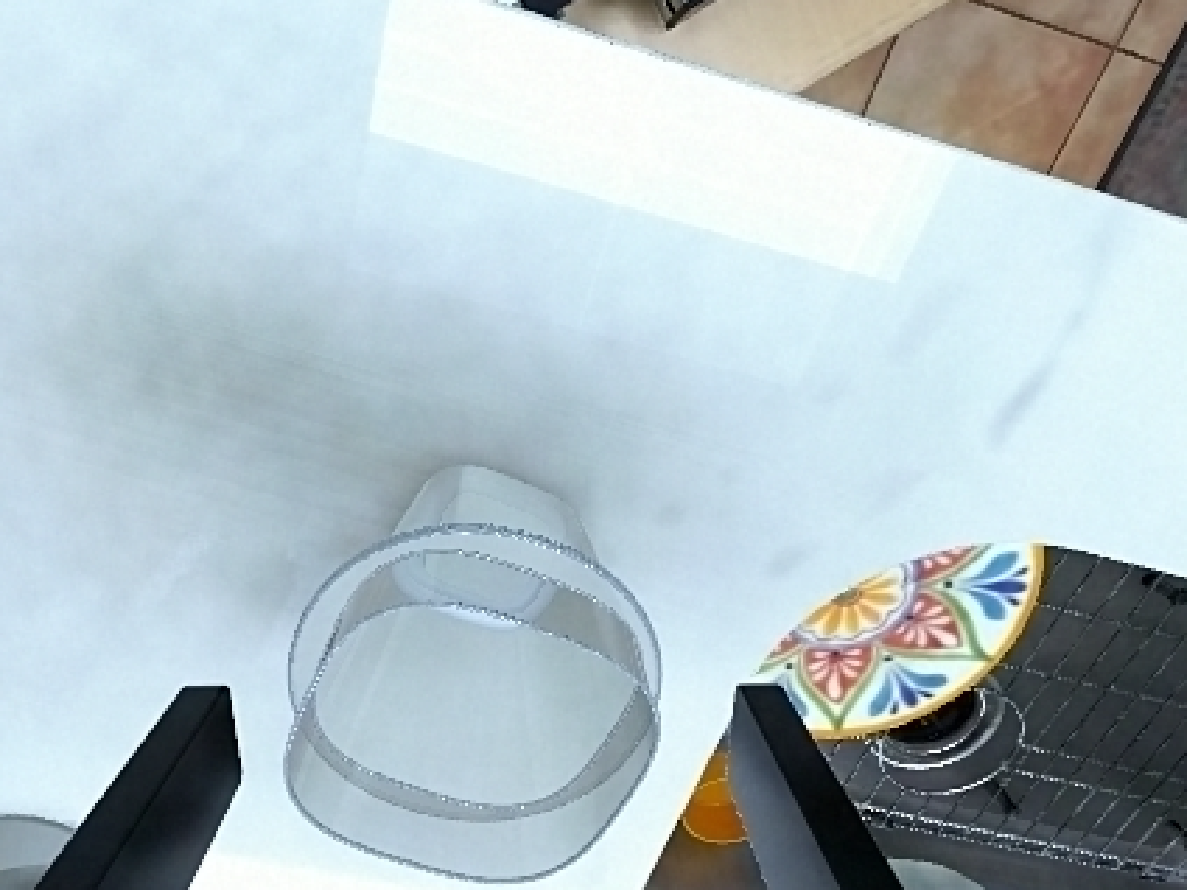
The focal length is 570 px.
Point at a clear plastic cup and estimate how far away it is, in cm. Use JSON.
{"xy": [466, 673], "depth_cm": 15.3}
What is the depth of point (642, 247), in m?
0.137
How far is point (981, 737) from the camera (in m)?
0.518
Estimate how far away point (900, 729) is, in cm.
53.9
